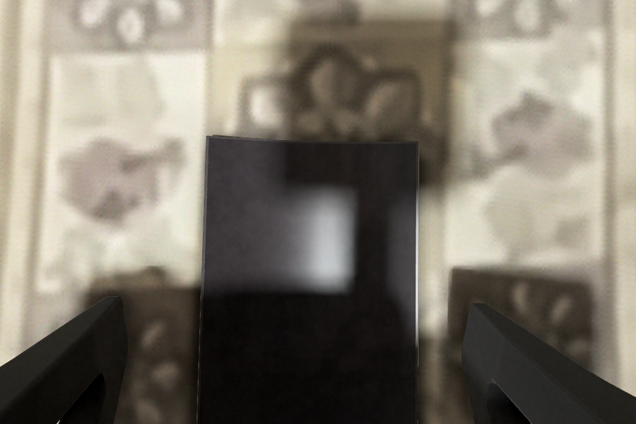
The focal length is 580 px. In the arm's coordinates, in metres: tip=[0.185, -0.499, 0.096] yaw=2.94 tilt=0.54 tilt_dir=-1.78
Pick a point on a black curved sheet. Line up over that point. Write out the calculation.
Black curved sheet: pixel (310, 233)
Where the gripper would land: (292, 308)
Offset right in the image ≈ 0.004 m
Offset up in the image ≈ 0.017 m
Image right, in the arm's axes = (cos(yaw), sin(yaw)) = (cos(2.94), sin(2.94)) = (-0.980, 0.200)
Image up, in the arm's axes = (-sin(yaw), cos(yaw)) = (-0.200, -0.980)
Move = offset right * image right + offset up * image up = 0.004 * (-0.980, 0.200) + 0.017 * (-0.200, -0.980) = (-0.007, -0.016) m
Goal = tip + move = (0.185, -0.499) + (-0.007, -0.016) = (0.178, -0.515) m
Distance to move = sqrt((-0.007)^2 + (-0.016)^2) = 0.017 m
Lined up already (within 0.02 m)? 0.017 < 0.02, so yes
